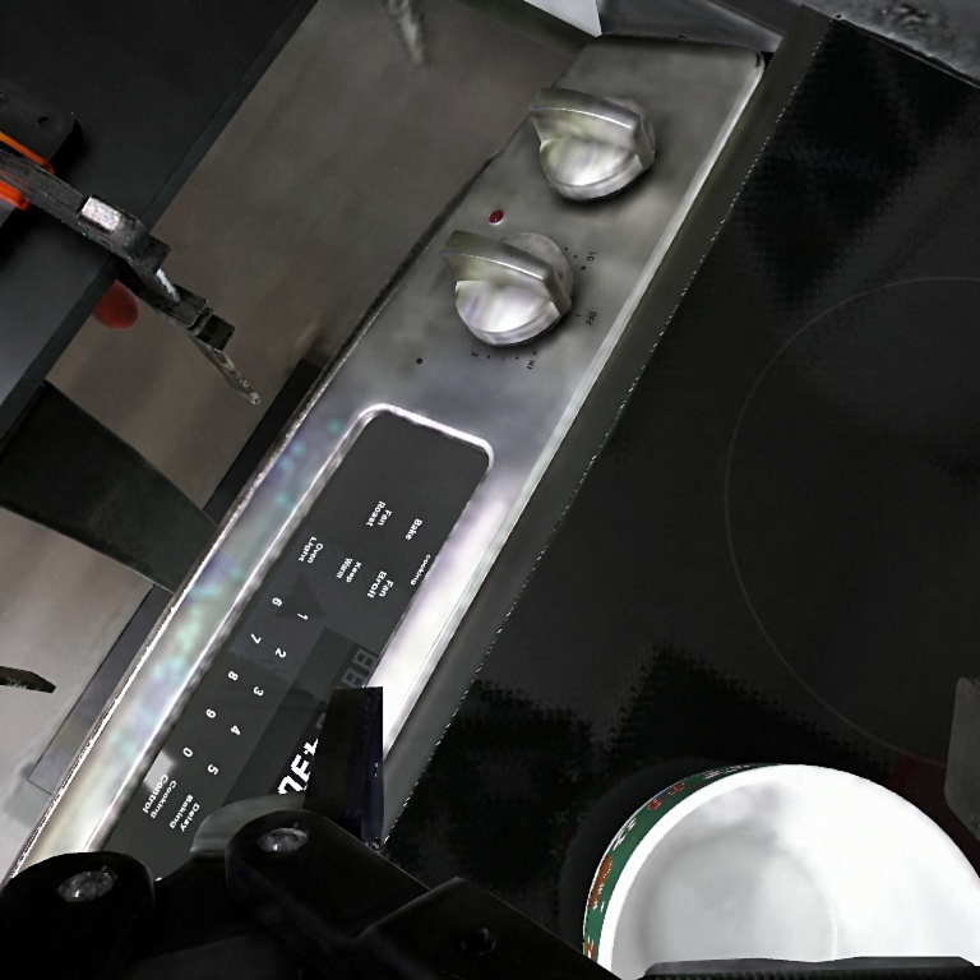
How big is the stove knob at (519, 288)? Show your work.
Physical span ≈ 5.2 cm
Edges: (455, 285), (571, 291)
Span in the image = sqrt((571 - 455)^2 + (291 - 285)^2) = 116 px
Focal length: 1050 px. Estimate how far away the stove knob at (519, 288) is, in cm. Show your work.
Depth = focal length * physical span / span in the image = 1050 * 5.2 / 116 = 47.1 cm
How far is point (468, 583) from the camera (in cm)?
41.3
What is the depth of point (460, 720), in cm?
40.5
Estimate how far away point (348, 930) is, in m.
0.095
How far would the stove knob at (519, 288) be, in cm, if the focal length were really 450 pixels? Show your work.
Depth = focal length * physical span / span in the image = 450 * 5.2 / 116 = 20.2 cm
